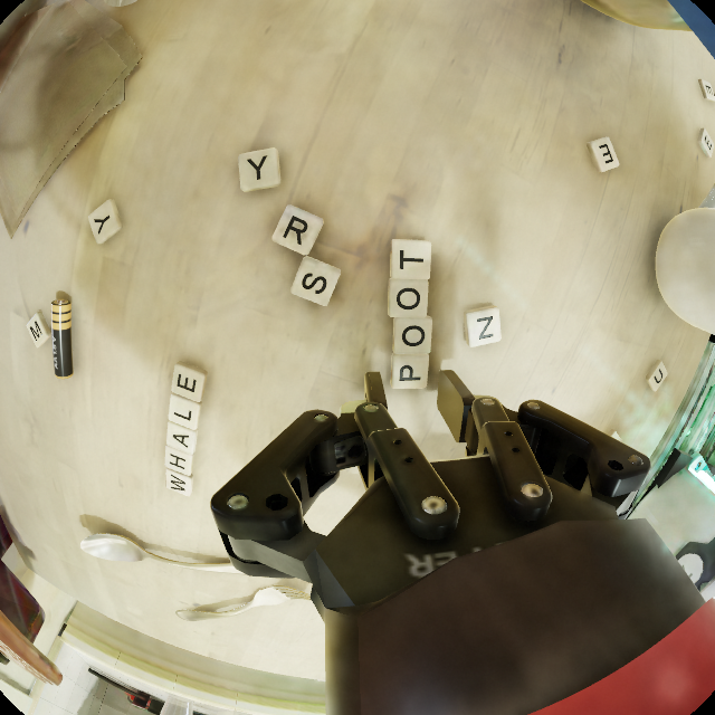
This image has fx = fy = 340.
When you look at this picture and think about how far things are from the camera, which would you say is nearer, the battery at pixel column 60, row 352 or the silver spoon at pixel column 134, row 552?
(A) the silver spoon (B) the battery
(B) the battery
Depth estimate for the surface at column 346, row 210, please.
(A) 6.8 cm (B) 14.9 cm
(B) 14.9 cm
If you measured from the camera, how much farther would the surface at column 360, row 527 be than the surface at column 554, row 655?
(A) 5.0 cm (B) 2.6 cm
(A) 5.0 cm
